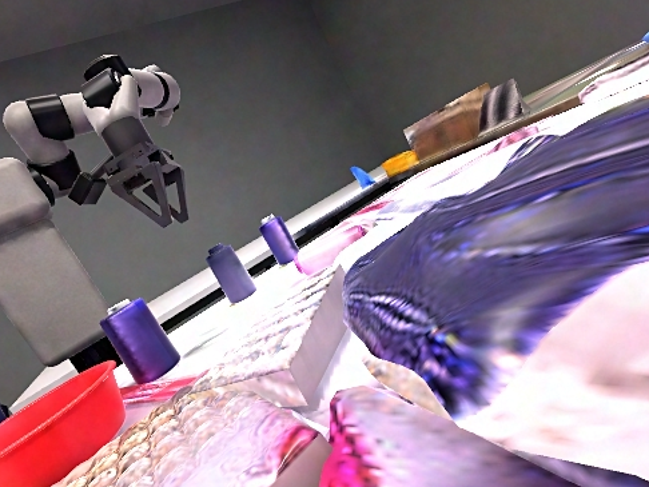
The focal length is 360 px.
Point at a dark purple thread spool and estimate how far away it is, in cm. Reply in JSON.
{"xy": [140, 362], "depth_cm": 40.2}
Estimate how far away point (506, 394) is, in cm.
8.8
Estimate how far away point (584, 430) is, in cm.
8.1
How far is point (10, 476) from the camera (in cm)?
25.1
